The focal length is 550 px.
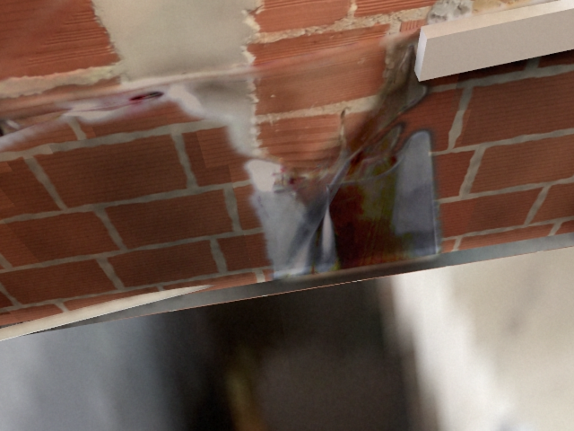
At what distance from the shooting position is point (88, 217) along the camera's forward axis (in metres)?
1.316

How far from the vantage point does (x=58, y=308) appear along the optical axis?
1.664 meters

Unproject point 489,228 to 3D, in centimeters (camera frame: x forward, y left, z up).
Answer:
(166.2, -60.9, -3.9)

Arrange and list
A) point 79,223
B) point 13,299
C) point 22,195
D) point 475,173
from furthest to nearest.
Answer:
point 13,299, point 475,173, point 79,223, point 22,195

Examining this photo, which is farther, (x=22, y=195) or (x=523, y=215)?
(x=523, y=215)

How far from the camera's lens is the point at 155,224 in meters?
1.383

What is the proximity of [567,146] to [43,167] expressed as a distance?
4.076 ft

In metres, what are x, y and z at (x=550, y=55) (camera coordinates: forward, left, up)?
(1.114, -0.530, 0.323)

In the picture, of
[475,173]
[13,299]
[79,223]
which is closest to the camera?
[79,223]

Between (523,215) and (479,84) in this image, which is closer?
(479,84)

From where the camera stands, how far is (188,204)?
4.375ft

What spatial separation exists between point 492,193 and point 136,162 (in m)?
0.948

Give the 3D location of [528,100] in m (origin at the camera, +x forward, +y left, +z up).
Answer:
(1.215, -0.531, 0.254)

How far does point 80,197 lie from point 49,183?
79 mm

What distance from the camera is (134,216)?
1342mm

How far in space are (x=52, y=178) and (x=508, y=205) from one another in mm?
1209

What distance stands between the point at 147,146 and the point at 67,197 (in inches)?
9.87

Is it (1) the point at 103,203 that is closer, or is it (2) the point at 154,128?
(2) the point at 154,128

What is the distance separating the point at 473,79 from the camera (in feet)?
3.726

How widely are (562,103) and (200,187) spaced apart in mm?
846

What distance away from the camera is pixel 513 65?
1.122 meters

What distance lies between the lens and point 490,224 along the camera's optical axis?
1.645 m

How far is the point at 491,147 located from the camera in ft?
4.381
